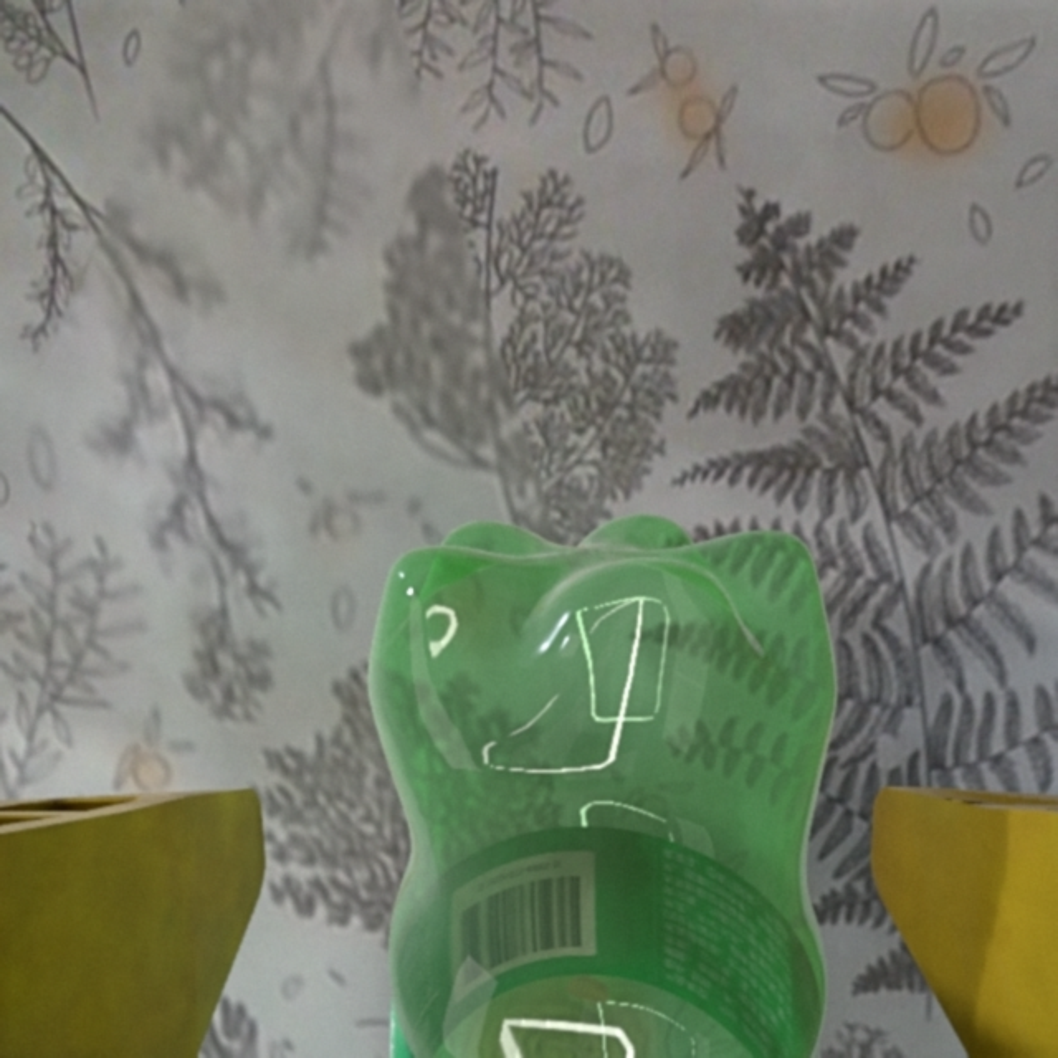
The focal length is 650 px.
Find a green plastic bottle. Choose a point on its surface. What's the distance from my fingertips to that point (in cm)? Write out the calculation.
Where the fingertips would meet: pixel (570, 840), depth ≈ 8.9 cm
Green plastic bottle: pixel (561, 852), depth ≈ 6.4 cm
Forward = object depth - fingertip depth = 6.4 - 8.9 = -2.5 cm
Right of the fingertips ≈ -0.2 cm
Down from the fingertips ≈ -1.1 cm
Total distance = √(forward² + right² + down²) = √((-2.5)² + (-0.2)² + (-1.1)²) = 2.7 cm
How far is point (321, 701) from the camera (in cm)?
12.7
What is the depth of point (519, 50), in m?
0.114
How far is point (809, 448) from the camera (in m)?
0.120
